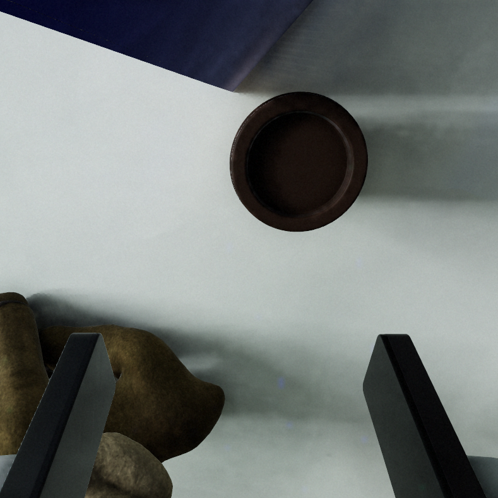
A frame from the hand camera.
Along the tool's pointing axis, how far past the tip is the spot at pixel <454, 88>? (in millimeters) -> About 121 millimetres.
What's the distance to the spot at pixel <447, 356> from the camera position? (in millimeters) -> 223 millimetres from the camera.
Straight-line distance, gripper fingertips to the spot at pixel <48, 305>? (in millimeters) -> 167 millimetres, roughly.
Check whether the end effector's approach axis comes within 50 millimetres of the spot at pixel <454, 88>. -> No.
